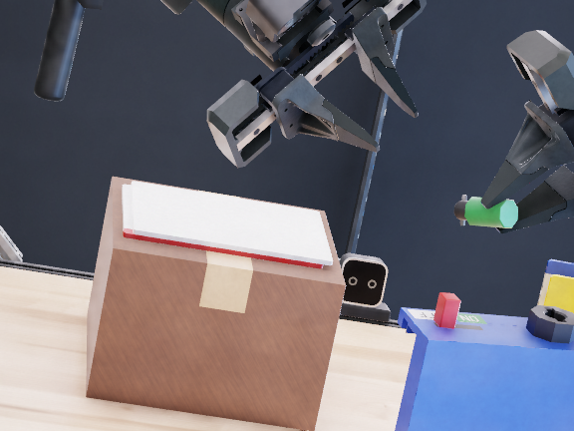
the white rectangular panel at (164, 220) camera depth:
1.9 metres
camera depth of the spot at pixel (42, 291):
2.0 metres
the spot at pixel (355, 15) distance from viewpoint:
1.7 metres
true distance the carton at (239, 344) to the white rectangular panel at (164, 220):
0.1 metres
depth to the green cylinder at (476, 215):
1.6 metres
